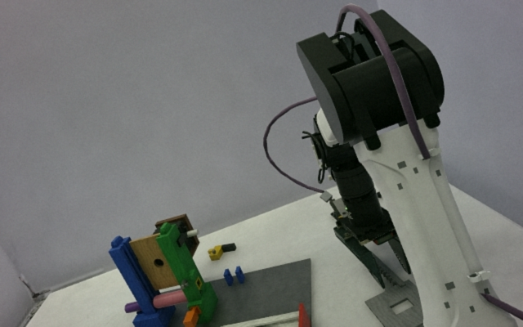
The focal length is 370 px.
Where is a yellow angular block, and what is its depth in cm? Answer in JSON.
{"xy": [221, 248], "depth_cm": 92.3}
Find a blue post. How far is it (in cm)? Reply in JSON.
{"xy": [129, 267], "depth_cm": 68.1}
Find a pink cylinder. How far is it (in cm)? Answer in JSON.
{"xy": [171, 300], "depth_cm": 70.2}
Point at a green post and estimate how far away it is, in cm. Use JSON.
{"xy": [194, 284], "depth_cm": 68.4}
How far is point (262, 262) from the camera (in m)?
0.83
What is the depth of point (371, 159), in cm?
30.8
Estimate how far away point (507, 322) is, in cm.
29.1
